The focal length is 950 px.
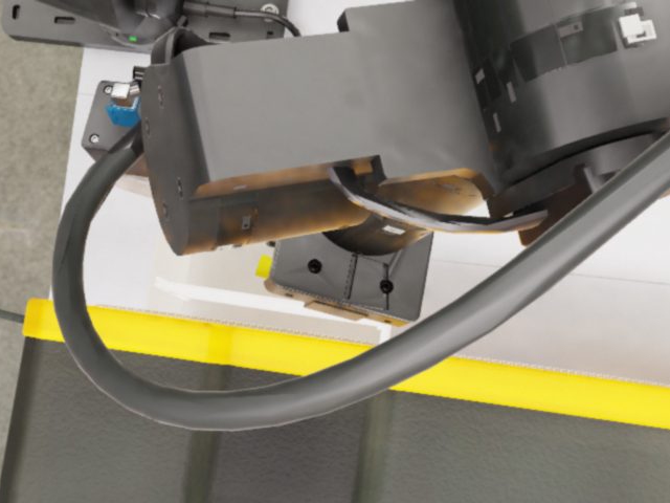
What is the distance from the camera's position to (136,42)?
0.650 m

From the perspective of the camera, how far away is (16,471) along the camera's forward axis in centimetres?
32.9

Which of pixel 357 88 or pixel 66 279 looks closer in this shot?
pixel 357 88

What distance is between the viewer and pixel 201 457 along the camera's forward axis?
0.330 m

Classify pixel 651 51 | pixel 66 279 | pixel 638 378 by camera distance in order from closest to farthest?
pixel 651 51
pixel 66 279
pixel 638 378

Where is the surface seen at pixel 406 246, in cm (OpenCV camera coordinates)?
(2.9, -0.2, 38.9)

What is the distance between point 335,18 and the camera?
0.668 metres

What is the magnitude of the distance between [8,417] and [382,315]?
102.1 centimetres

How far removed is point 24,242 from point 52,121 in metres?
0.174

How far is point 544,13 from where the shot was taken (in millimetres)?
221

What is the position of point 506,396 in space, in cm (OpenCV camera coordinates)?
(5.9, 5.0, 32.6)

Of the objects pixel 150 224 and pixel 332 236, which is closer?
pixel 332 236

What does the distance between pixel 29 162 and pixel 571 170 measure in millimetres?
1186

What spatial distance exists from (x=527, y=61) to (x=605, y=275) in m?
0.446

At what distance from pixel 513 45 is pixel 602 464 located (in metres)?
0.163

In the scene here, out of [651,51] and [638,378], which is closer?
[651,51]

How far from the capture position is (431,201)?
1.012 feet

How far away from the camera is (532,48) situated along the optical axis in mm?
222

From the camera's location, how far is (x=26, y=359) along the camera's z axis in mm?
337

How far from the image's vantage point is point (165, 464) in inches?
12.86

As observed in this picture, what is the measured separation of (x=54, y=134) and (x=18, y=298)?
0.232m

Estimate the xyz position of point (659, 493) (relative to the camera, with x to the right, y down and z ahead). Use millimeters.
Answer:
(110, 82, 322)

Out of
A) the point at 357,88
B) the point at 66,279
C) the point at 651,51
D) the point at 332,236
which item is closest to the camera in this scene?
the point at 651,51
